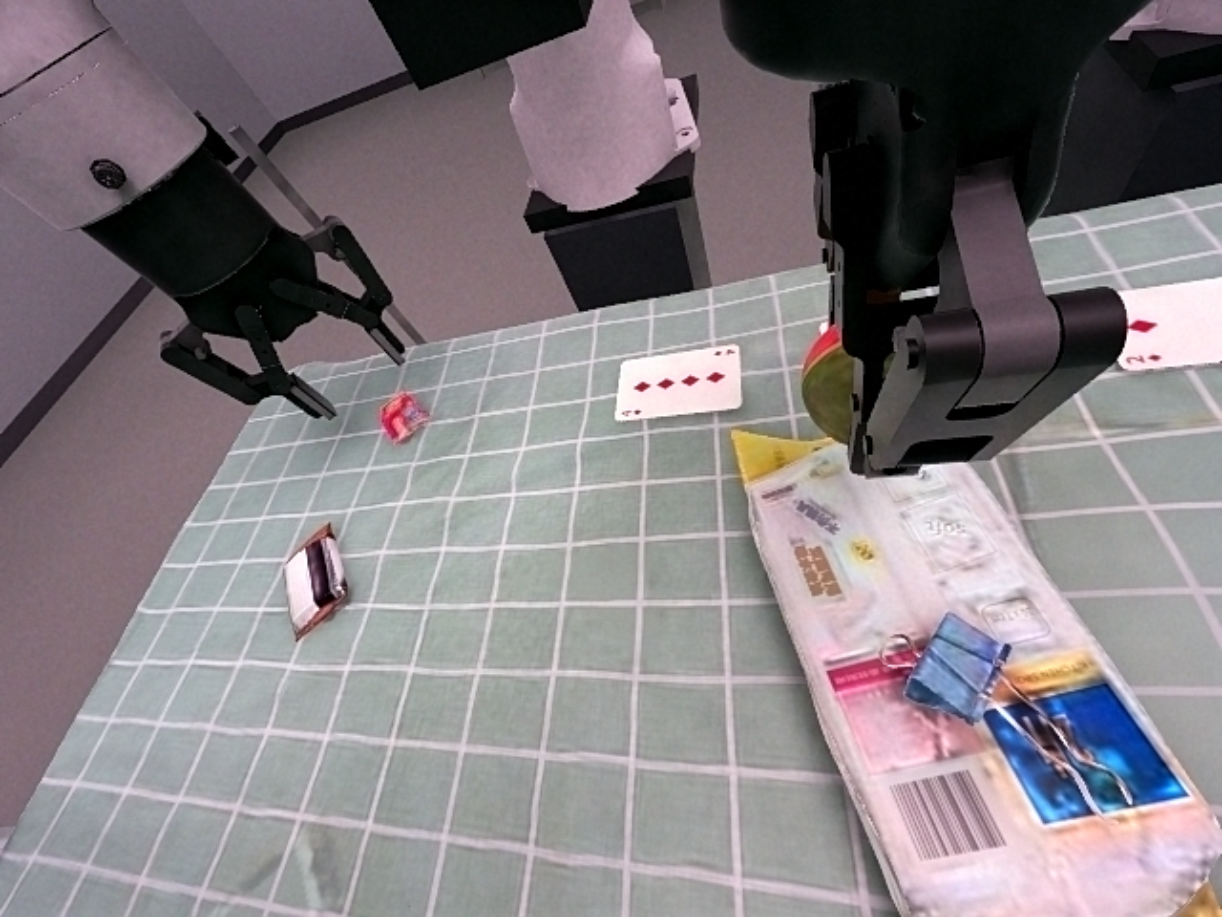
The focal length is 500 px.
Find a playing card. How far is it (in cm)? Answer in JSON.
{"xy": [707, 383], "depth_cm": 34.0}
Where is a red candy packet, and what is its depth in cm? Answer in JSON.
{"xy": [401, 421], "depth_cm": 41.3}
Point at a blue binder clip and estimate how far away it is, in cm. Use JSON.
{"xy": [969, 652], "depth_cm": 16.7}
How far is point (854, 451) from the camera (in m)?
0.161
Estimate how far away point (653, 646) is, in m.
0.264
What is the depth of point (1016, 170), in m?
0.078
